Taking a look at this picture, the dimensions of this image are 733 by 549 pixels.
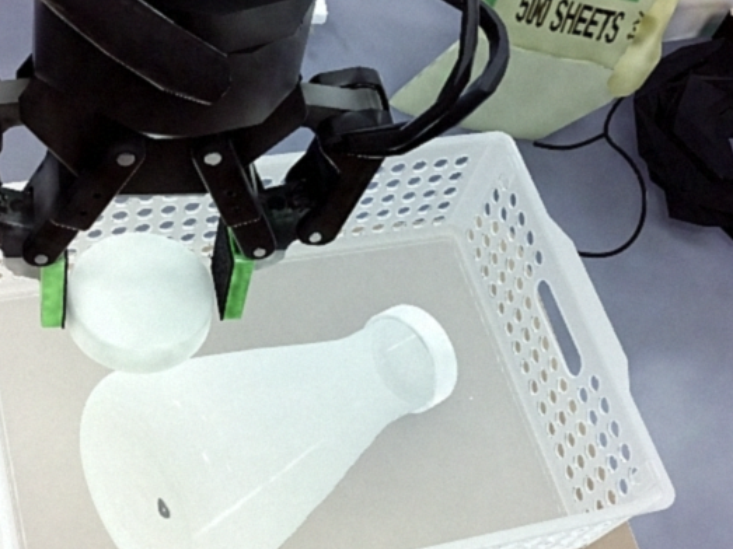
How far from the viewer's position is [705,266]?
6.358ft

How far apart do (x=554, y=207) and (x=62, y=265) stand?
1592mm

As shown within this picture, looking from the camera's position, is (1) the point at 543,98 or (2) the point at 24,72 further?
(1) the point at 543,98

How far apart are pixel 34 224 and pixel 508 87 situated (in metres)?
1.605

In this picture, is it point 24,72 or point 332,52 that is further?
point 332,52

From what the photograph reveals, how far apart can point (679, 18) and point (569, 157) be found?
0.368 meters

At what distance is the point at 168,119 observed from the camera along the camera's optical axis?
1.030ft

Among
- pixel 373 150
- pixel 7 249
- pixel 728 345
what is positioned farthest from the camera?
pixel 728 345

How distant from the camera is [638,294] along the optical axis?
187.5cm

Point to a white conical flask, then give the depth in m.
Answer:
[212, 504], 0.465 m

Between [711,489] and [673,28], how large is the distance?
0.866m

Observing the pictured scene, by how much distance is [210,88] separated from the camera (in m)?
0.282

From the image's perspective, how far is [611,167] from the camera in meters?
2.010

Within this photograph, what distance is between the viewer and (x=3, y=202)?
0.381 m

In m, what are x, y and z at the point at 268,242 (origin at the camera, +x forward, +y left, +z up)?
(0.403, 0.032, 0.010)

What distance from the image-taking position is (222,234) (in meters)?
0.422

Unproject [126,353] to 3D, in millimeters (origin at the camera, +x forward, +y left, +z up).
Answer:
(412, 82, -27)

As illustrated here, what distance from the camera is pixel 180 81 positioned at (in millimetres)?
279
